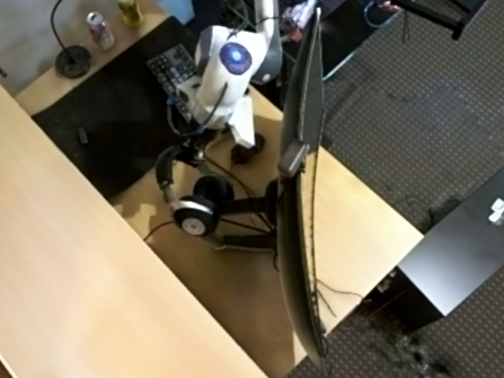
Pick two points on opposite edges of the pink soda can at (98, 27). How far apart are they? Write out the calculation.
Actual size ≈ 12.3 cm
Edges: (93, 11), (106, 49)
Apparent size = √((106 - 93)² + (49 - 11)²) = 40 px
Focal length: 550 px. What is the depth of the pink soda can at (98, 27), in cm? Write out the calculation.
Depth = focal length · actual size / apparent size = 550 · 12.3 / 40 = 169.1 cm
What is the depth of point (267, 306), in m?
1.50
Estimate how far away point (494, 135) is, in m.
2.41
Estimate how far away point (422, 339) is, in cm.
217.2
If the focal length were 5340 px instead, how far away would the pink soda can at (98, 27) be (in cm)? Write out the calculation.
Depth = focal length · actual size / apparent size = 5340 · 12.3 / 40 = 1642.0 cm
